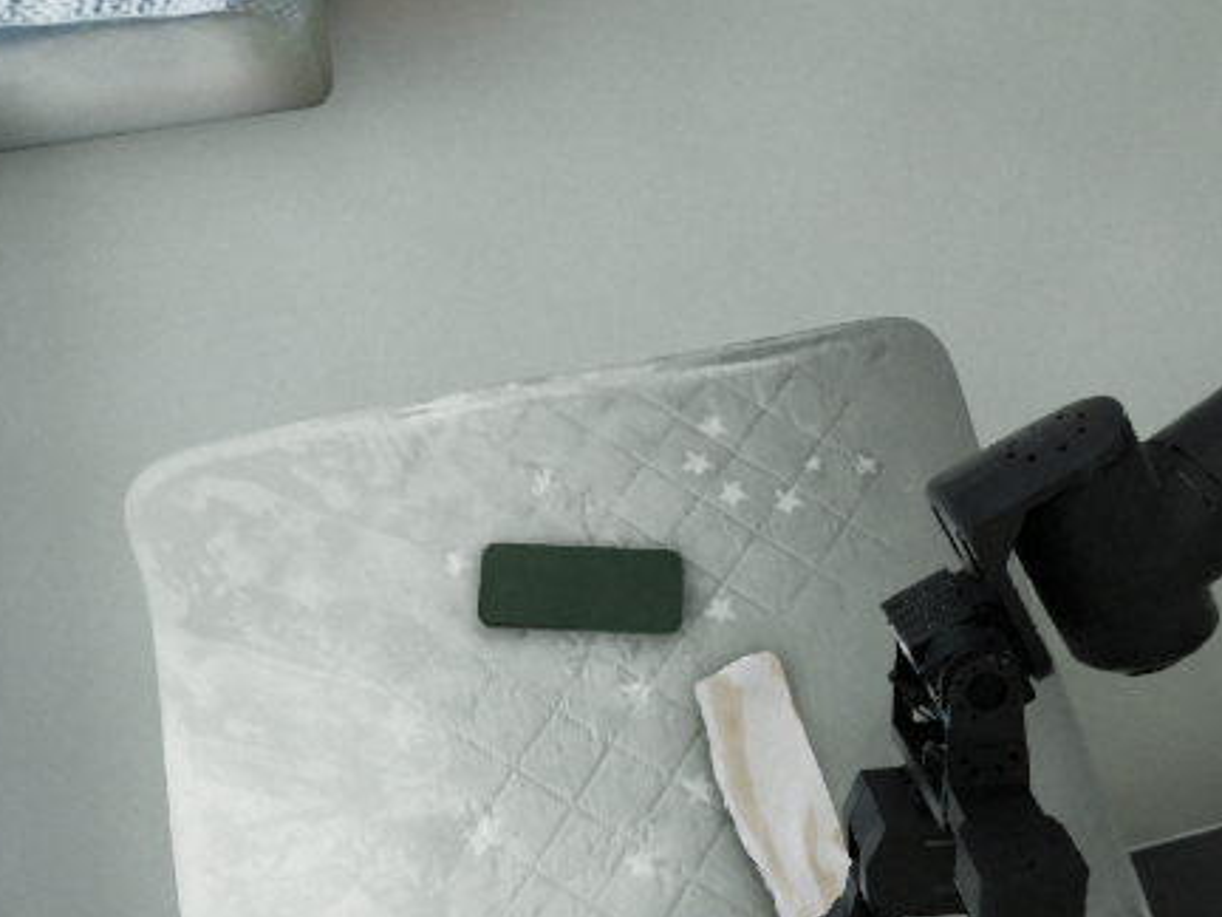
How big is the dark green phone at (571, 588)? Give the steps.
Physical size ≈ 15.6 cm
Opposite edges: (480, 585), (681, 592)
Size in pixels = sqrt((681 - 480)^2 + (592 - 585)^2) = 201 px
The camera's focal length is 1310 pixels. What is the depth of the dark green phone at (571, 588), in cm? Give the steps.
Depth = focal length * physical size / size in pixels = 1310 * 15.6 / 201 = 101.7 cm
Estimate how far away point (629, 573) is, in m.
1.025
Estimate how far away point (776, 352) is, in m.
1.117
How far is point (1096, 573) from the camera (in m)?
0.621
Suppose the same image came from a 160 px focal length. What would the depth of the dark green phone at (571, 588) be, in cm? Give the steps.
Depth = focal length * physical size / size in pixels = 160 * 15.6 / 201 = 12.4 cm
